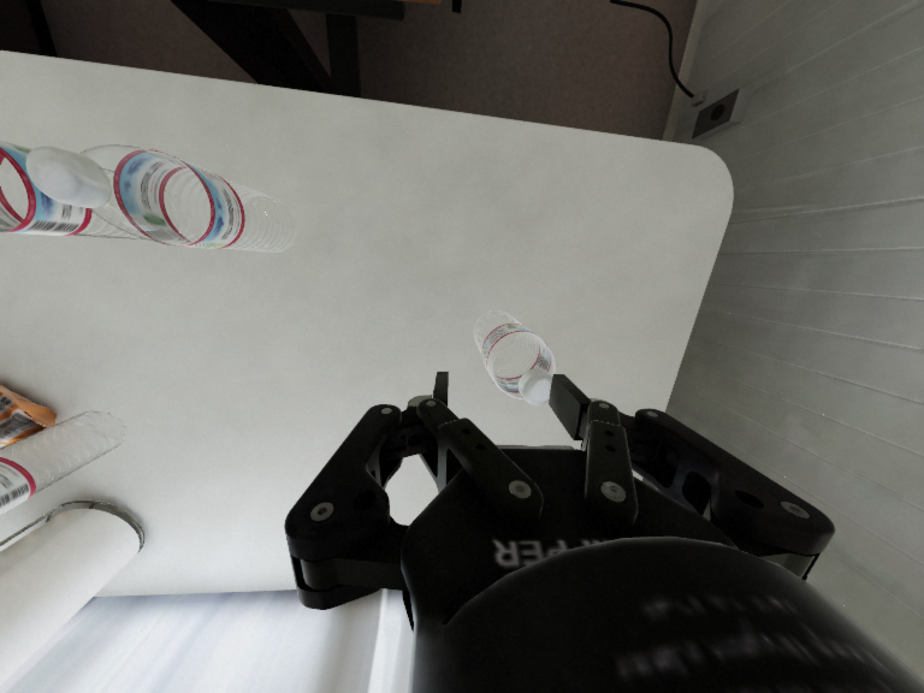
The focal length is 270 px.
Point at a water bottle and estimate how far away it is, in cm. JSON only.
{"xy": [241, 220], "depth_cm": 23.5}
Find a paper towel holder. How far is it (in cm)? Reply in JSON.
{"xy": [130, 517], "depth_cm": 43.1}
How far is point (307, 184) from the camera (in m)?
0.320
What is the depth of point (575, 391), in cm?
14.1
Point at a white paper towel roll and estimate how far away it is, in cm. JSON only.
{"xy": [49, 594], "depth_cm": 34.1}
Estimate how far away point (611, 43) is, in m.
0.899
